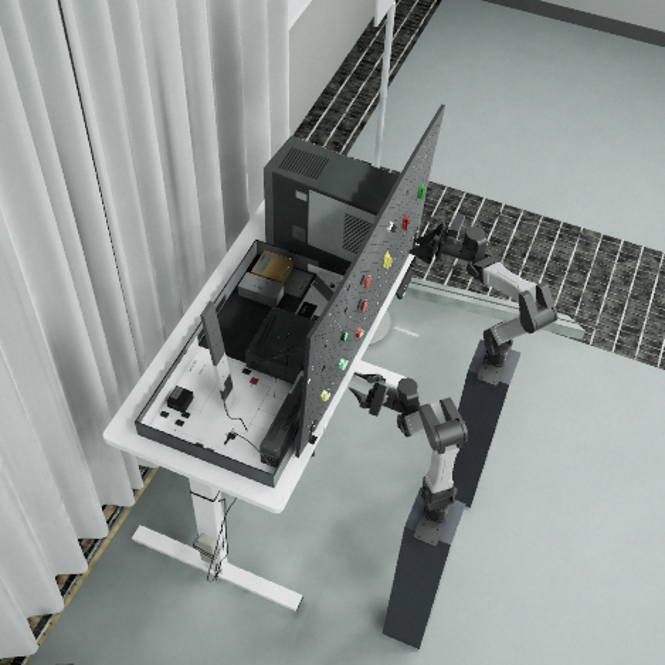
Q: is the point at (281, 560) closer than 6.3 ft to the camera
Write 1 for yes and 0 for no.
A: 0
Q: is the small carton located at (272, 265) closer than 5.8 ft to the camera
Write 1 for yes and 0 for no.
A: 0
Q: is the grey adapter located at (247, 289) closer than 20 ft to the camera
Write 1 for yes and 0 for no.
A: 1
Q: is the point at (350, 312) closer than 15 ft to the camera
Write 1 for yes and 0 for no.
A: 1
Q: is the point at (196, 306) closer than 20 ft to the camera
Write 1 for yes and 0 for no.
A: 1
Q: is the point at (562, 531) closer than 8 ft to the camera
Write 1 for yes and 0 for no.
A: 0
